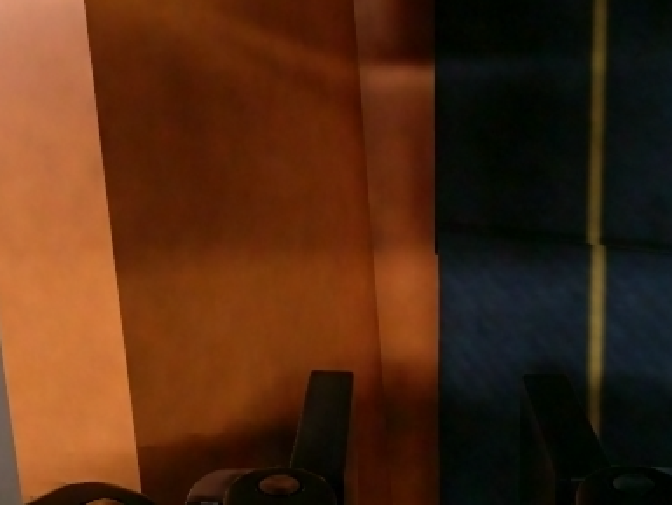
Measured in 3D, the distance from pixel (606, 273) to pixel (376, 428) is 6 cm.
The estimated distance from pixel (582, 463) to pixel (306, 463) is 3 cm.
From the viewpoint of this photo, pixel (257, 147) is 15 cm away.
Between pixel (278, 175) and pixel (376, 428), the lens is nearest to pixel (278, 175).
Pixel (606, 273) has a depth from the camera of 15 cm.
